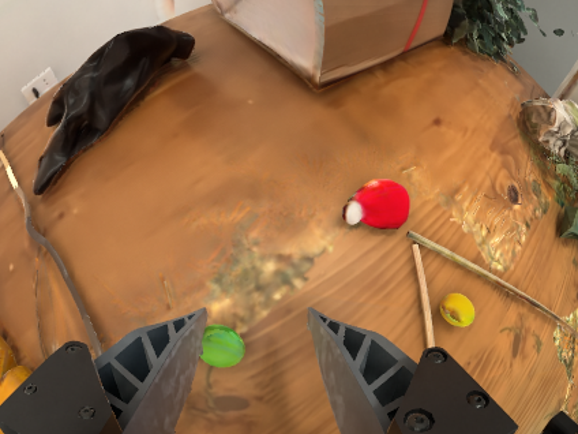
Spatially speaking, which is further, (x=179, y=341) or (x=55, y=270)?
(x=55, y=270)

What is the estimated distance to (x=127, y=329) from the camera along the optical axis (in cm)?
15.0

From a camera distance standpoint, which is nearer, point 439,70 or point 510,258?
point 510,258

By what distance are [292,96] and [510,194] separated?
0.802 ft

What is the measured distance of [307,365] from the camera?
0.154 m

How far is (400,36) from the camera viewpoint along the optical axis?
231mm

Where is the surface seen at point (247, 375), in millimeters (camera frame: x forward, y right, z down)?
(148, -24, 99)

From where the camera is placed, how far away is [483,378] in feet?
0.506

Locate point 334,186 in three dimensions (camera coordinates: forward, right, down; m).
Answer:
(0.202, 0.034, -0.023)

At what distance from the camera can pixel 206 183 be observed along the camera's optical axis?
194mm

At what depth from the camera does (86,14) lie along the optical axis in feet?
1.667

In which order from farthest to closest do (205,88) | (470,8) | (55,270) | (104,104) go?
(470,8), (205,88), (104,104), (55,270)

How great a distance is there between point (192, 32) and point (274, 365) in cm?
35.8

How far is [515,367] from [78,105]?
17.61 inches

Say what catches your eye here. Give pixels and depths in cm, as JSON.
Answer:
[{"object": "crumpled black cloth", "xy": [87, 89], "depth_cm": 17.3}, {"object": "fir sprig", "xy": [563, 167], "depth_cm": 21.2}, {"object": "crumpled paper", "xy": [560, 130], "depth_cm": 20.4}, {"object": "red santa hat ornament", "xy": [390, 206], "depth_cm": 17.5}, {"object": "grey-brown cord", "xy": [79, 306], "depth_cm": 14.2}]

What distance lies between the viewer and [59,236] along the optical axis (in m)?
0.166

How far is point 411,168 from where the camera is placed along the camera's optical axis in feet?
0.685

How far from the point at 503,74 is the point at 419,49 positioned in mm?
187
